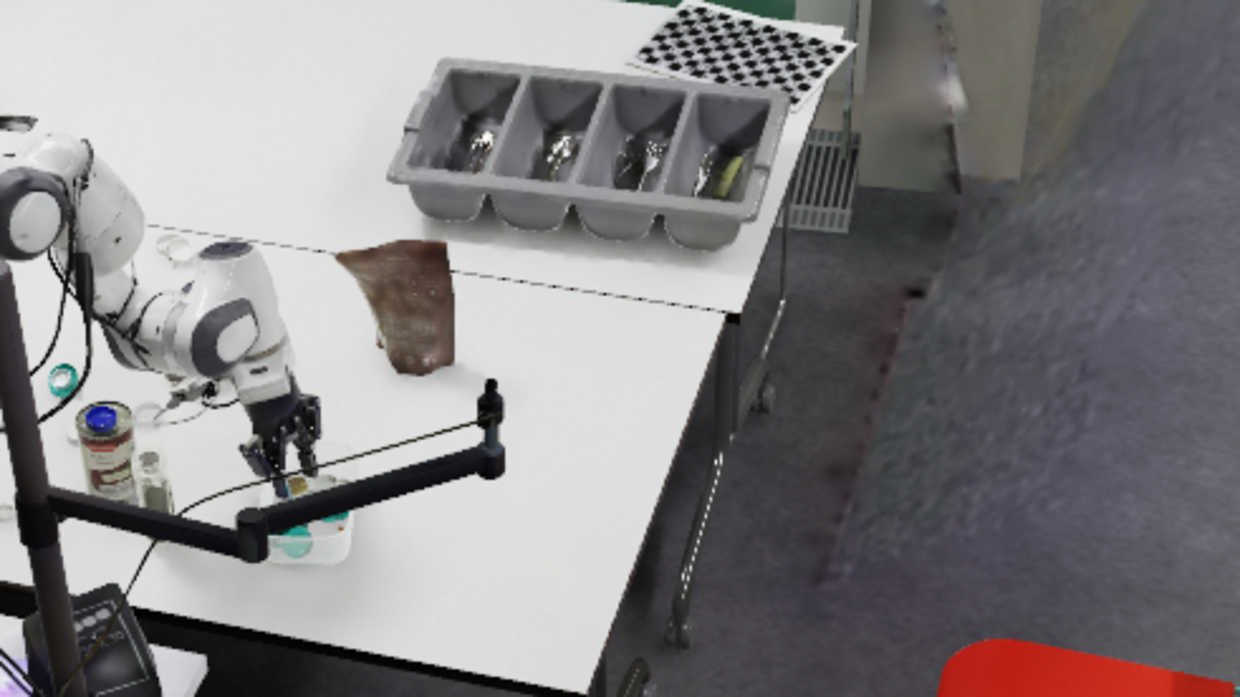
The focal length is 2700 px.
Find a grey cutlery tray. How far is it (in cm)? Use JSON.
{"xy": [518, 172], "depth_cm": 395.0}
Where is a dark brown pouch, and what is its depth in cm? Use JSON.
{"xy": [402, 306], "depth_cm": 359.9}
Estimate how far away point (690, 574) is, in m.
4.196
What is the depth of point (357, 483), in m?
2.658
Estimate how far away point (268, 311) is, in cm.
329.8
